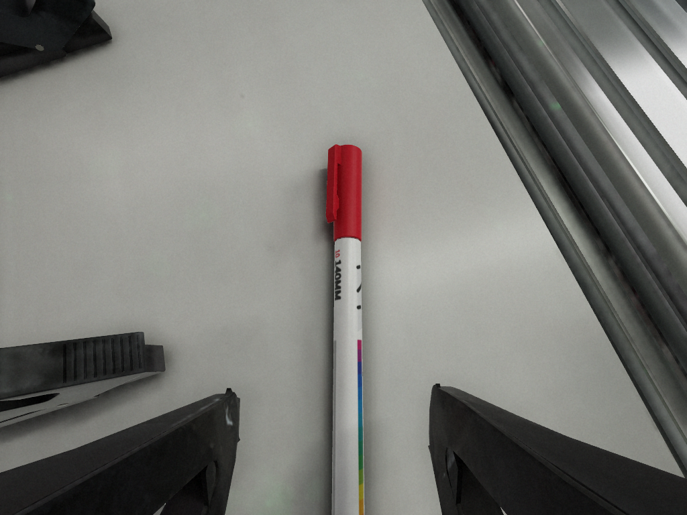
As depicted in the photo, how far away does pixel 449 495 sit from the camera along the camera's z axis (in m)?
0.061

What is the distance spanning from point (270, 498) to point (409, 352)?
67mm

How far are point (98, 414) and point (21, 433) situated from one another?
1.05 inches

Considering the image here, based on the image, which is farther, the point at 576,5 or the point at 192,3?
the point at 192,3

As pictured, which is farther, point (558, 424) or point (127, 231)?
point (127, 231)

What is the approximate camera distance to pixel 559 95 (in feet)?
0.486

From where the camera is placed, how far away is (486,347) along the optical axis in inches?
4.79

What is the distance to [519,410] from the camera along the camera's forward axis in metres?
0.115

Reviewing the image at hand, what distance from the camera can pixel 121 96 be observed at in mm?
159

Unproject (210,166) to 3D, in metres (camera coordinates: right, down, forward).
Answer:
(-0.059, -0.040, 0.147)

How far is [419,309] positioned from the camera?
0.126 meters

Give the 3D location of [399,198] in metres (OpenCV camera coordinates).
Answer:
(0.024, -0.025, 0.140)

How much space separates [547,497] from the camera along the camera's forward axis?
0.033 m

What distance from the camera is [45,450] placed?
11.4cm

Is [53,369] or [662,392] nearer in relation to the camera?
[53,369]

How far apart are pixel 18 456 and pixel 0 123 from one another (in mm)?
147

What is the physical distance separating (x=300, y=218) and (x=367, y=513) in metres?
0.107
